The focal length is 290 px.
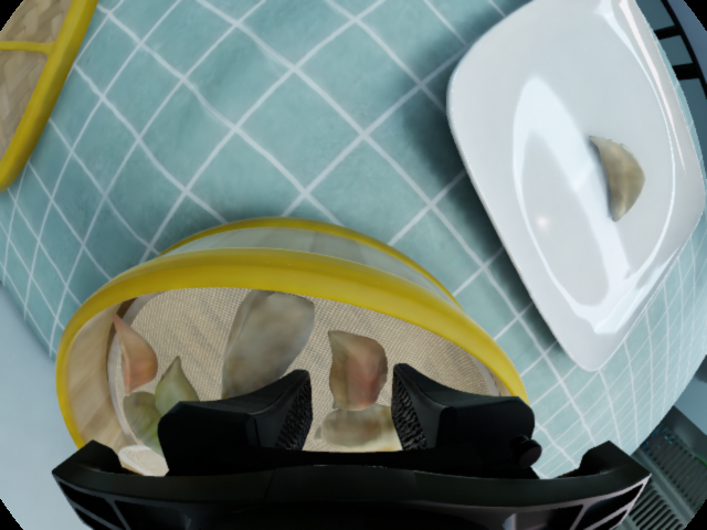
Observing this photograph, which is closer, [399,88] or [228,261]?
[228,261]

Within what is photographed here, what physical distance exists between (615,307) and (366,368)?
8.08 inches

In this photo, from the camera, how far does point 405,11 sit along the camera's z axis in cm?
10.6

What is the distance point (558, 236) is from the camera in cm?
14.3

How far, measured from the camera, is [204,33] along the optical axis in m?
0.105

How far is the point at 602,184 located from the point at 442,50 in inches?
5.13

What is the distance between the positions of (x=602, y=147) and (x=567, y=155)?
0.028 meters

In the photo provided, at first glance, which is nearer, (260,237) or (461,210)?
(260,237)

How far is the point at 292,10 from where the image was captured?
0.336 ft

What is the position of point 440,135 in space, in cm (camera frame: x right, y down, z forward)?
(4.3, -6.4, 12.9)

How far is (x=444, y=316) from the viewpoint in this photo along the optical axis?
0.259 feet

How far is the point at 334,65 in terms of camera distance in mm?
115

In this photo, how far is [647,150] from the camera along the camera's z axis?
0.423 feet

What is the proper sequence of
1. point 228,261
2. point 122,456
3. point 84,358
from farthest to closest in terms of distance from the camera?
1. point 122,456
2. point 84,358
3. point 228,261

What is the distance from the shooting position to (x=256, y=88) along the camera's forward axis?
113 millimetres

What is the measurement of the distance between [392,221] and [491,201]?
0.160 ft

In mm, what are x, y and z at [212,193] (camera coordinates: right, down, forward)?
(-69, -35, 129)

